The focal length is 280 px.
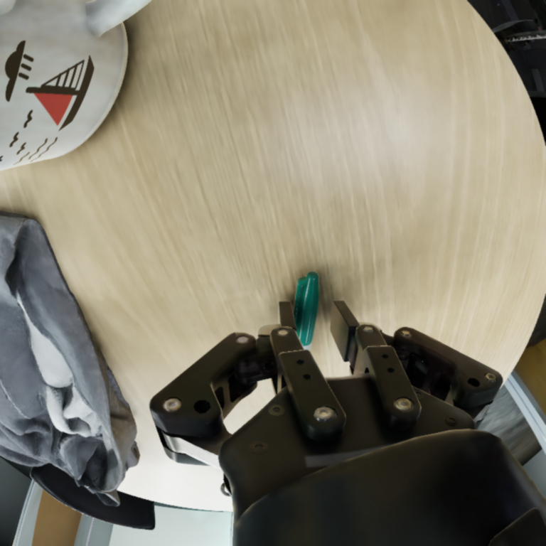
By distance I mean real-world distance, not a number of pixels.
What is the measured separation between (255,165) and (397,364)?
111mm

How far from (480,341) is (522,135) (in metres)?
0.19

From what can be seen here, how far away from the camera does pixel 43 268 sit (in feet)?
0.49

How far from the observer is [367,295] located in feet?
0.57

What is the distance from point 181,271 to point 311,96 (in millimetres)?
120

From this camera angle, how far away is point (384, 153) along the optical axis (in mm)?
128

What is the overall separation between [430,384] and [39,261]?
0.25 meters

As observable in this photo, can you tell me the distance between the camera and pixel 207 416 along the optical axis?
0.07 meters

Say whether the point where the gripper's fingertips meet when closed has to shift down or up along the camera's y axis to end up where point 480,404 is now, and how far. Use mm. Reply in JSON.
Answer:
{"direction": "down", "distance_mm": 24}

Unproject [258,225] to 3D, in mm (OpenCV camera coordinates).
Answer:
(-8, -25, 147)

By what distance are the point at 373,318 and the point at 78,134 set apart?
0.21 m

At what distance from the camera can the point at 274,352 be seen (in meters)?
0.11

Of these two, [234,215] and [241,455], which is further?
[234,215]

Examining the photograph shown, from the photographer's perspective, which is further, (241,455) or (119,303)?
(119,303)

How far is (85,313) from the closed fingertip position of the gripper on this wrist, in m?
0.16

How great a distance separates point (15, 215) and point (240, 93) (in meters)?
0.16

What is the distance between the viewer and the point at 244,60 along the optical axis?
0.341ft

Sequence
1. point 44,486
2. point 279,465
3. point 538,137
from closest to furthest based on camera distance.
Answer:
point 279,465, point 538,137, point 44,486

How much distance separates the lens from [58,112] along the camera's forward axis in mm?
72

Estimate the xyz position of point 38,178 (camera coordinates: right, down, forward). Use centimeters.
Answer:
(-14.8, -5.9, 12.2)

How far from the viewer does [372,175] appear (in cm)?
13.5

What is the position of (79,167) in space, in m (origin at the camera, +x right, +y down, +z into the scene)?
(-0.110, -0.060, 0.123)

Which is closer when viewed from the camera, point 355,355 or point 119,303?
point 355,355

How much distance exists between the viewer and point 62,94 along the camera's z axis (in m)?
0.07

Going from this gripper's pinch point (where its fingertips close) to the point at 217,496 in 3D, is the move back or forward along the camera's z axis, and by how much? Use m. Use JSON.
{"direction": "forward", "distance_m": 0.226}

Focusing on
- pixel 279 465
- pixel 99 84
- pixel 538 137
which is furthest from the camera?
pixel 538 137

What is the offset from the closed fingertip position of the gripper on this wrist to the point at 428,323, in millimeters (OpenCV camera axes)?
(97, 13, 17)
